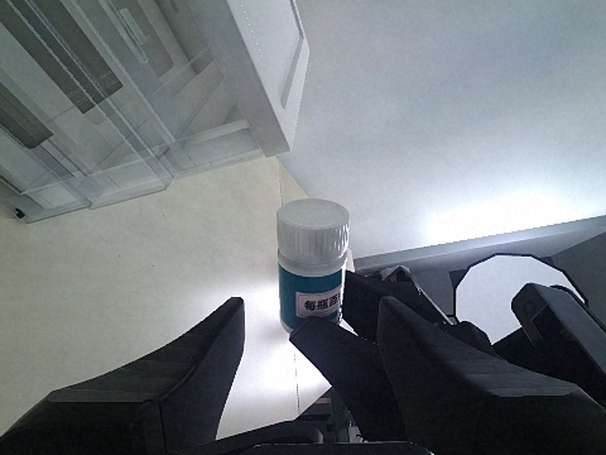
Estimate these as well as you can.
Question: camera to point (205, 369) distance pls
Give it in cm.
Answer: ~7.5 cm

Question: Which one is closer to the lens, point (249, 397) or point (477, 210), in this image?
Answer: point (249, 397)

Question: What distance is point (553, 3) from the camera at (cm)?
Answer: ~50.1 cm

